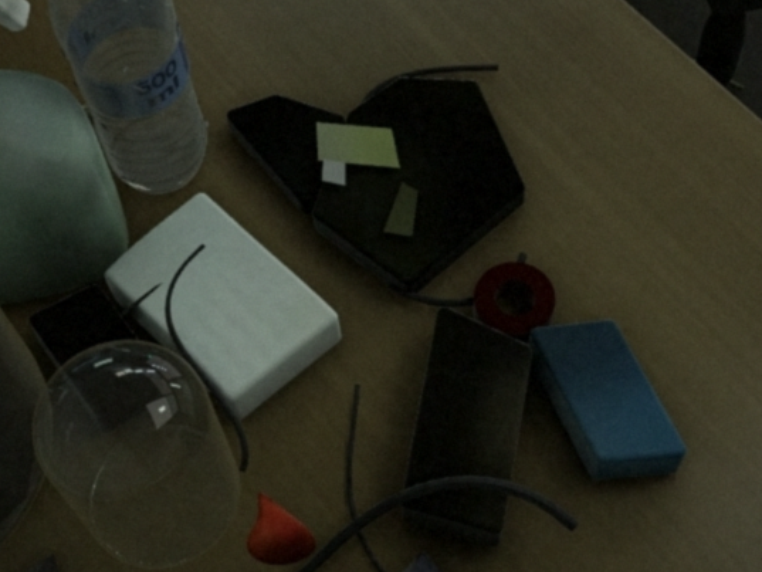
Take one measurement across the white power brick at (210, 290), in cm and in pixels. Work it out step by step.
Real size ≈ 12.2 cm
Edge pixels: (149, 231), (296, 375)
Size in the image = sqrt((296 - 149)^2 + (375 - 231)^2) = 206 px
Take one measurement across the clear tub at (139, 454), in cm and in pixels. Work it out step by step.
Real size ≈ 8.0 cm
Edge pixels: (66, 502), (212, 405)
Size in the image = sqrt((212 - 66)^2 + (502 - 405)^2) = 175 px
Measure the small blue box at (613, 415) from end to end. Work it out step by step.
Real size ≈ 9.4 cm
Edge pixels: (566, 325), (645, 475)
Size in the image = sqrt((645 - 566)^2 + (475 - 325)^2) = 170 px
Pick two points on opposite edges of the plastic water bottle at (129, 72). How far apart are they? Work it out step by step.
Real size ≈ 6.2 cm
Edge pixels: (78, 87), (186, 56)
Size in the image = sqrt((186 - 78)^2 + (87 - 56)^2) = 112 px
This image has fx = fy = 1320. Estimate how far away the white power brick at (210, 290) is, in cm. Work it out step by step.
Distance from the camera = focal length * real size / size in the image = 1320 * 12.2 / 206 = 78.2 cm
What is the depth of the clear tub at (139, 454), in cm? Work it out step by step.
Distance from the camera = focal length * real size / size in the image = 1320 * 8.0 / 175 = 60.3 cm
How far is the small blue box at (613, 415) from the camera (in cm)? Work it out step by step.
Distance from the camera = focal length * real size / size in the image = 1320 * 9.4 / 170 = 73.0 cm
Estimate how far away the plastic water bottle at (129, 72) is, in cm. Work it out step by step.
Distance from the camera = focal length * real size / size in the image = 1320 * 6.2 / 112 = 73.1 cm
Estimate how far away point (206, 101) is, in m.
0.85
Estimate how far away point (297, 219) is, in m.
0.81
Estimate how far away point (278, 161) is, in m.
0.81
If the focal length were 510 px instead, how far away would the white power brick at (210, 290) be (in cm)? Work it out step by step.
Distance from the camera = focal length * real size / size in the image = 510 * 12.2 / 206 = 30.2 cm
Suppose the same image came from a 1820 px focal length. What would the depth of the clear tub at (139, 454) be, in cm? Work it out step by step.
Distance from the camera = focal length * real size / size in the image = 1820 * 8.0 / 175 = 83.2 cm
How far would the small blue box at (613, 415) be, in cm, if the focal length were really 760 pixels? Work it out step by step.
Distance from the camera = focal length * real size / size in the image = 760 * 9.4 / 170 = 42.0 cm
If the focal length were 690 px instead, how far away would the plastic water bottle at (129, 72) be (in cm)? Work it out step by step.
Distance from the camera = focal length * real size / size in the image = 690 * 6.2 / 112 = 38.2 cm
